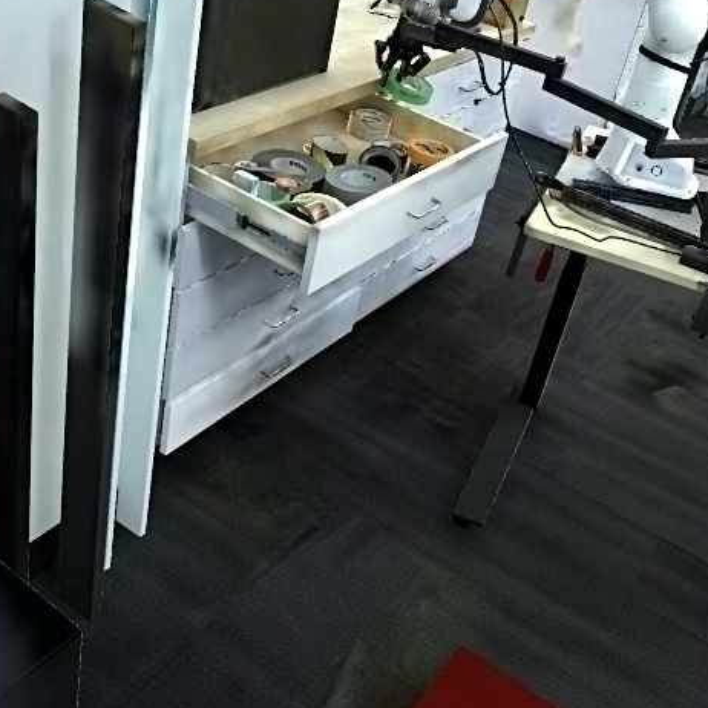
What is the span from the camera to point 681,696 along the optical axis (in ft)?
7.026

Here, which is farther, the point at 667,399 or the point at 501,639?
the point at 667,399

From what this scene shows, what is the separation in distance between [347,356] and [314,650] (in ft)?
3.467

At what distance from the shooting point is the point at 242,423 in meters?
2.591

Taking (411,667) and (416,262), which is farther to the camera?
(416,262)

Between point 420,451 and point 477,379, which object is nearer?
point 420,451

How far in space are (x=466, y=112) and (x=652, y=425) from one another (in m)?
1.053

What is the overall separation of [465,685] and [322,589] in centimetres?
36.2

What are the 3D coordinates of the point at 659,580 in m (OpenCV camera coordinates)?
(0.729, 0.538, 2.416)

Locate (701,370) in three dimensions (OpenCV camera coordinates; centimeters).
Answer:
(111.9, 5.1, 324.5)

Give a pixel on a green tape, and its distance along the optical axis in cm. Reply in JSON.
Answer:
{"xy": [417, 83], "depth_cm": 232.8}

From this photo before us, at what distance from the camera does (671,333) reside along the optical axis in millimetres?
3406

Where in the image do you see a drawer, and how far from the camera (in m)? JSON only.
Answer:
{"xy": [333, 324], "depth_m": 2.700}

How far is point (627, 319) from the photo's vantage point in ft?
11.239

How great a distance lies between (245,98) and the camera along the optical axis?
2057mm

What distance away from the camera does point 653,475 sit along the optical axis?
274.3 centimetres

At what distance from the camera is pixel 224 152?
2186 mm

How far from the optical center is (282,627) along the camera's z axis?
208.7cm

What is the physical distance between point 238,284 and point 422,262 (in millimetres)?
1005
